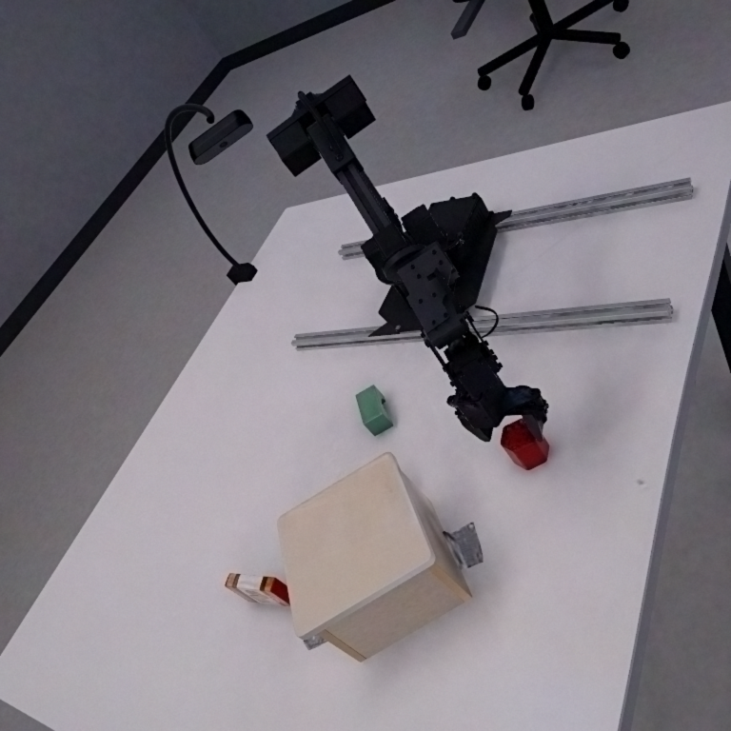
If I'm looking through this camera, how far away is the green block @ x=373, y=413?
1. 1.732 m 2. 3.303 m 3. 0.476 m 4. 0.908 m
=> 4
Which one is farther, camera-wise: the wooden drawer box @ x=372, y=542 or the point at x=673, y=248?
1. the point at x=673, y=248 2. the wooden drawer box @ x=372, y=542
=> 1
Estimate the camera's range to the point at x=725, y=314.
1. 1.160 m 2. 0.555 m
=> 1
